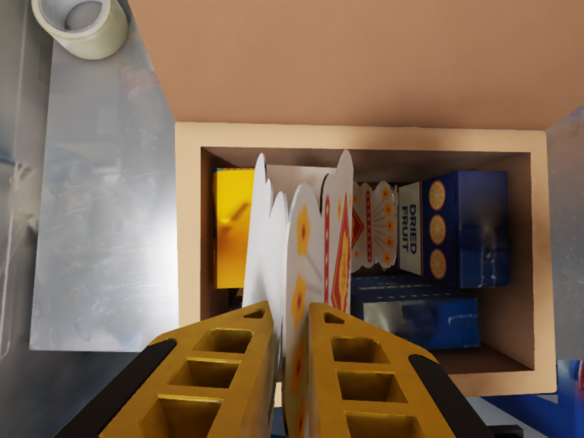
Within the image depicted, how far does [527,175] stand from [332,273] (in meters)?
0.250

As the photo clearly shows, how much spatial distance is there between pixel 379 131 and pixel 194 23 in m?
0.160

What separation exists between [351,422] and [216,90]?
0.711ft

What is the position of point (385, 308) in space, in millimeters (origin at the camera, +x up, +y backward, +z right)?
(-87, -301, 91)

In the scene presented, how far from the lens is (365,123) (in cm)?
25.6

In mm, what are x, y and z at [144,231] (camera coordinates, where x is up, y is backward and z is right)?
(-18, -435, -207)

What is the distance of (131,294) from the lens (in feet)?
1.411

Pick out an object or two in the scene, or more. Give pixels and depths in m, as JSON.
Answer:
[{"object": "white scalloped box", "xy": [292, 267], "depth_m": 0.072}, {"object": "white tape roll", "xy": [81, 40], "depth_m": 0.396}, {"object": "dark blue carton", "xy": [439, 211], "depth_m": 0.318}]

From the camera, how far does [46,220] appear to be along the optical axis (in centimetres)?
42.5

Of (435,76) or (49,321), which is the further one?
(49,321)

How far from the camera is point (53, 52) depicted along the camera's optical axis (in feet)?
1.427

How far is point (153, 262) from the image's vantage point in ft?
1.425

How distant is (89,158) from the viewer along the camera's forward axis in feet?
1.421

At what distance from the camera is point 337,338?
0.237 feet

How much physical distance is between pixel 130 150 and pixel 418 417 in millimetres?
479

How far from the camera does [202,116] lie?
0.242 metres

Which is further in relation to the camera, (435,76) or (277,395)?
(277,395)

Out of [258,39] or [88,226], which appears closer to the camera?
[258,39]
